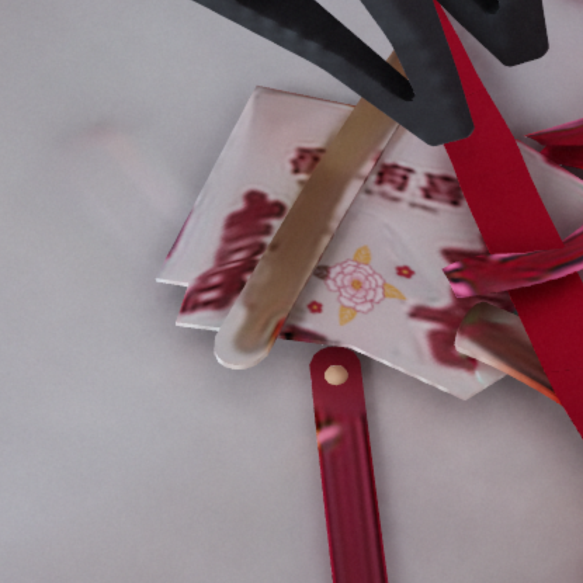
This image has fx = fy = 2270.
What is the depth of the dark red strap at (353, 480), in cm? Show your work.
Real span ≈ 1.4 cm
Edges: (322, 485), (374, 478)
Span in pixels = √((374 − 322)² + (485 − 478)²) = 52 px
Depth = focal length × real span / span in pixels = 2270 × 1.4 / 52 = 61.1 cm
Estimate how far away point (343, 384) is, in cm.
60.0
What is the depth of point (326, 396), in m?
0.597
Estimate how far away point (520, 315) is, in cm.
59.6
